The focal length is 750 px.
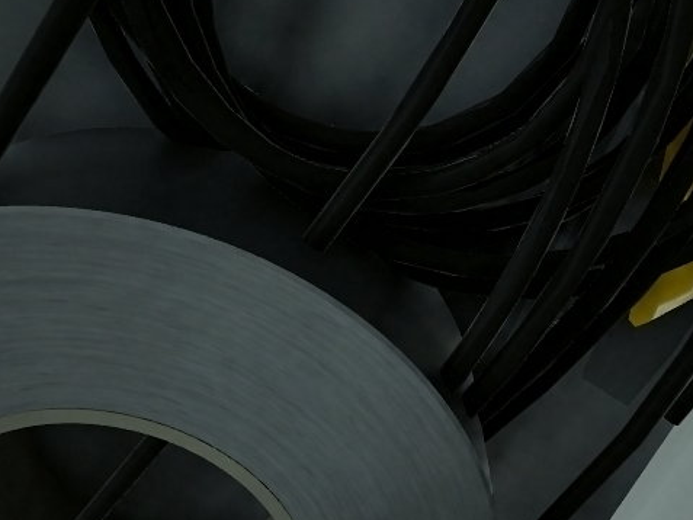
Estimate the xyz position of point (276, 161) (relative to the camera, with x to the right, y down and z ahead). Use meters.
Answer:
(-0.012, -0.017, 0.134)

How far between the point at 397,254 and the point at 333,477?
0.141 ft

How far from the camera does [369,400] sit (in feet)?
0.419

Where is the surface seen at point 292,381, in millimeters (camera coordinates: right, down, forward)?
(-9, 21, 127)

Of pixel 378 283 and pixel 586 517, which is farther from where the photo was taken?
pixel 586 517

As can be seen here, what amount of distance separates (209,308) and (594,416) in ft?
0.371

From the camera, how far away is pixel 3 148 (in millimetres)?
121

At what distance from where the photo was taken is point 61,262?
0.393 ft

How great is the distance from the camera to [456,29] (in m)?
0.114

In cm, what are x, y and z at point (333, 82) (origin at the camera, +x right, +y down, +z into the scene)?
(-0.3, -3.6, 15.4)

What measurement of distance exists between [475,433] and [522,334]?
0.022 m

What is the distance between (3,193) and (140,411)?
0.043 meters

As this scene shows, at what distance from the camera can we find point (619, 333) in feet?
0.583

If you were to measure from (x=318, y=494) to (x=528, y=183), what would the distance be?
6.9 cm

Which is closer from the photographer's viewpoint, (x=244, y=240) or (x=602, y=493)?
(x=244, y=240)

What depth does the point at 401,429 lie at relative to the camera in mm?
130

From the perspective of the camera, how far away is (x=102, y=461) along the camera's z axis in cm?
19.7

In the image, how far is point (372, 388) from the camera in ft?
0.415

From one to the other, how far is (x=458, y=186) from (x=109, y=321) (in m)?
0.064

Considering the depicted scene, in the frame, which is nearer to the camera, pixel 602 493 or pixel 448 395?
pixel 448 395

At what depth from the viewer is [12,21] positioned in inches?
6.00
